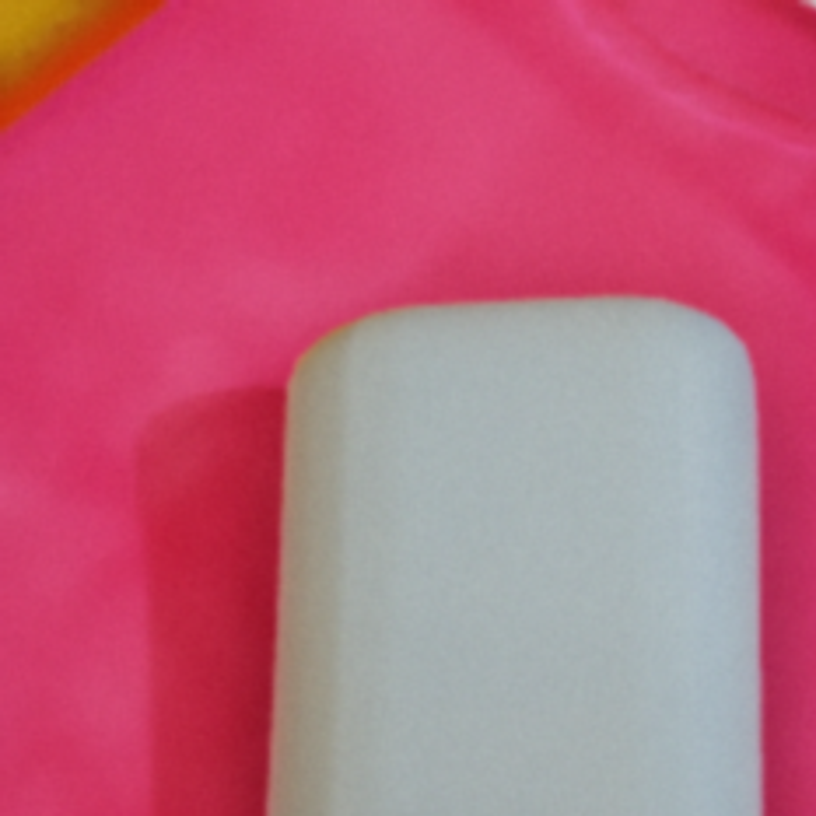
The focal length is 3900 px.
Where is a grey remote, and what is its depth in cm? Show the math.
Pixel: (499, 667)
Endpoints: (277, 653), (759, 653)
Span in the image = 759 - 277 = 482 px
True span ≈ 4.7 cm
Depth = focal length × true span / span in the image = 3900 × 4.7 / 482 = 38.0 cm
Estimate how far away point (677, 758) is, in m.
0.37
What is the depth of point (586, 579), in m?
0.38
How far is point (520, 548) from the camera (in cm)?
37.8
